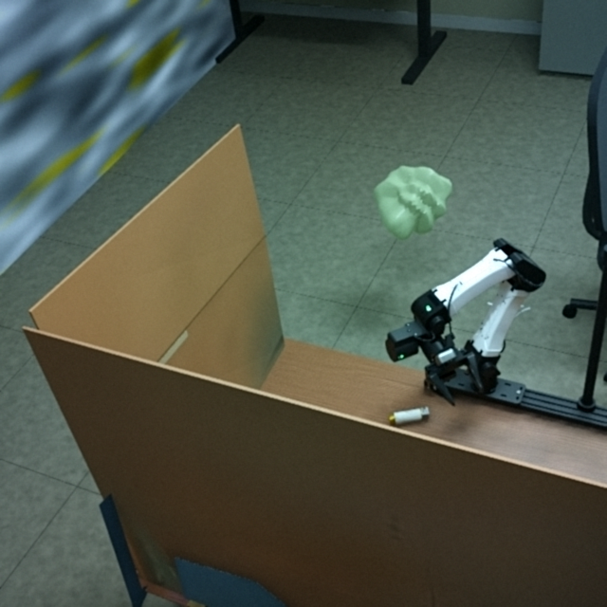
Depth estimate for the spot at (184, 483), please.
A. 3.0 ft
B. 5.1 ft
B. 5.1 ft
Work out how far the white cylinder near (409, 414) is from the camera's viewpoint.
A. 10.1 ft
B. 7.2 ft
B. 7.2 ft
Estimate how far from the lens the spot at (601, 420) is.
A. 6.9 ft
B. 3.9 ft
A. 6.9 ft
